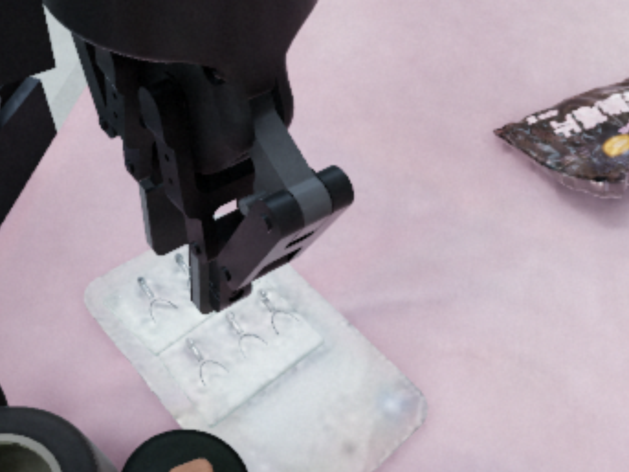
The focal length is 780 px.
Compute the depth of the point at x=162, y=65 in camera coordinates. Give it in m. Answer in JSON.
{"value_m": 0.218}
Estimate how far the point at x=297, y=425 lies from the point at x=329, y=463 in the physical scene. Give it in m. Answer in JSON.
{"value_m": 0.025}
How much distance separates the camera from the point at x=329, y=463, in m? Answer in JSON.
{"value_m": 0.383}
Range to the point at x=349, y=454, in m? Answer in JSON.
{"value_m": 0.386}
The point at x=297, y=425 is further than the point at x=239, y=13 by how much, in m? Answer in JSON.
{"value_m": 0.215}
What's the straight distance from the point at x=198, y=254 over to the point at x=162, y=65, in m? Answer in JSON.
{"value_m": 0.066}
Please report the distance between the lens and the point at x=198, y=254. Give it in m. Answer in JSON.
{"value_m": 0.257}
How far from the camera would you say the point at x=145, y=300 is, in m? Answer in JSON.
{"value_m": 0.431}
